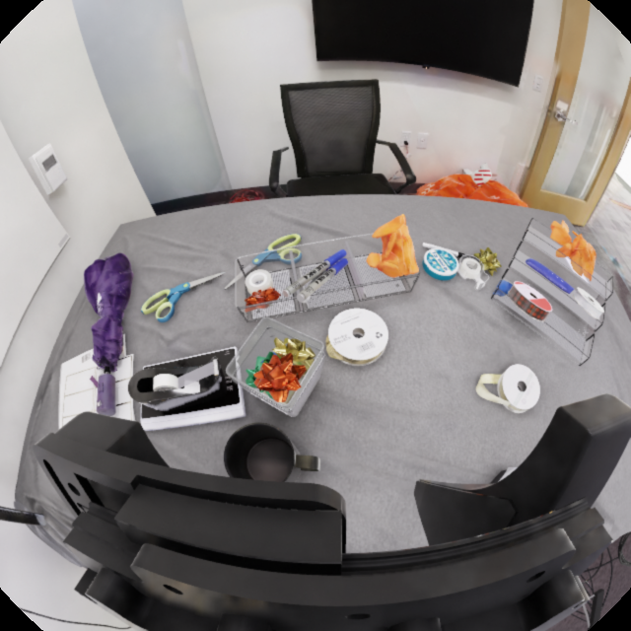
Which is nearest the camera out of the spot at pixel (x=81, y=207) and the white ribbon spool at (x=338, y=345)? The white ribbon spool at (x=338, y=345).
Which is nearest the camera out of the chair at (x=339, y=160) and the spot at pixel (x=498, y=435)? The spot at pixel (x=498, y=435).
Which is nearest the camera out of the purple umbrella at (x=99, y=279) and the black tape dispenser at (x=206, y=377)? The black tape dispenser.
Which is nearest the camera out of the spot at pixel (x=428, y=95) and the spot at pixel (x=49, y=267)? The spot at pixel (x=49, y=267).
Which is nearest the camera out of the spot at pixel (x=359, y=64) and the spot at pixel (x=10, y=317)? The spot at pixel (x=10, y=317).
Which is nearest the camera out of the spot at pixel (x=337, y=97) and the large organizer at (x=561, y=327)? The large organizer at (x=561, y=327).
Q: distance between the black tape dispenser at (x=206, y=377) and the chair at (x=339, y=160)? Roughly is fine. ~127 cm.
